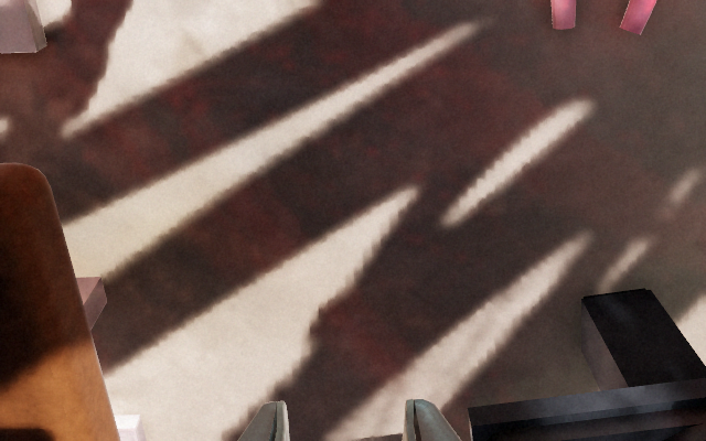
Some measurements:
pixel 39,331-the pliers at 635,17 closer to camera - Pixel 39,331
distance from camera to pixel 6,245 - 11.6 cm
distance between the pliers at 635,17 and pixel 6,245 - 30.0 cm
pixel 23,379 or pixel 660,411 nearer camera - Pixel 23,379
range offset pixel 660,343 behind pixel 92,427 - 21.3 cm
Euclidean distance pixel 660,411 to pixel 556,406 - 4.6 cm
camera depth of pixel 556,406 - 30.6 cm
